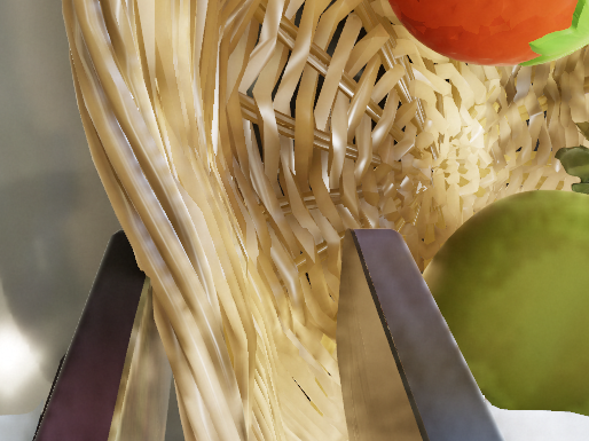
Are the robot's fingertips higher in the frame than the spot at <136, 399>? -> yes
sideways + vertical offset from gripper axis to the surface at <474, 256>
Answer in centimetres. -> right 4.2, down 1.2
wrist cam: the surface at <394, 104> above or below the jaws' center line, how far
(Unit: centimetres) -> up 0.8
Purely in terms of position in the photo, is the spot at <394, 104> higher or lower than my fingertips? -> higher
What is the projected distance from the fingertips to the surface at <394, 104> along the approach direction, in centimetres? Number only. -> 5.5
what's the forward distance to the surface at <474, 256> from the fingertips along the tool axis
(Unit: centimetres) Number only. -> 2.7
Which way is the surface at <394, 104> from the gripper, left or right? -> right
